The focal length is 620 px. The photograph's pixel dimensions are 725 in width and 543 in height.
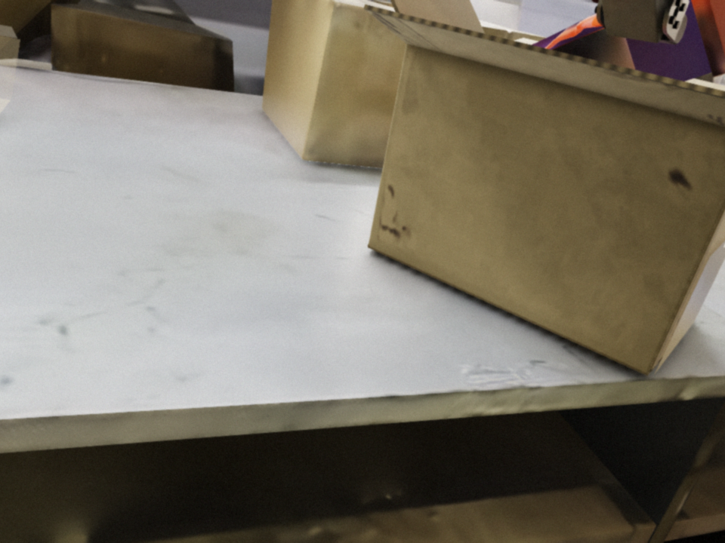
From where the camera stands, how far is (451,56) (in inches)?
13.60

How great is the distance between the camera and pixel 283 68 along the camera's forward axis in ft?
2.113

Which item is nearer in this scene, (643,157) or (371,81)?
(643,157)

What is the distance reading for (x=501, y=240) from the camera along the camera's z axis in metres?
0.357

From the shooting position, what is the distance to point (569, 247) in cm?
33.4

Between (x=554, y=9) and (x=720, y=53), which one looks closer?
(x=720, y=53)

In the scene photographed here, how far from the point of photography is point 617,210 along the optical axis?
12.38 inches

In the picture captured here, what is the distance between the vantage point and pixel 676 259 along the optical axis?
0.999 feet

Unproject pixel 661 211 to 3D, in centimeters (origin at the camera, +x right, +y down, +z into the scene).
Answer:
(14.7, -3.0, 30.3)

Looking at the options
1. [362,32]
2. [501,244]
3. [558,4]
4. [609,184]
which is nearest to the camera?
[609,184]

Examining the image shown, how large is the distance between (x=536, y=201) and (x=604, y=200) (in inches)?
1.42

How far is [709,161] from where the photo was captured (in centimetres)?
28.5

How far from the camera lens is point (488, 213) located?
0.357 metres

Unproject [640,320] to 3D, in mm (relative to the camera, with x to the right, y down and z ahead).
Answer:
(145, 26, 322)

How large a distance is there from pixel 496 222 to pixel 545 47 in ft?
0.453

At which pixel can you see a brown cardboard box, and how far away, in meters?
[488, 210], 0.356 meters

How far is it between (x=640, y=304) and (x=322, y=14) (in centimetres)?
37.2

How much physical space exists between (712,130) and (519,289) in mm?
127
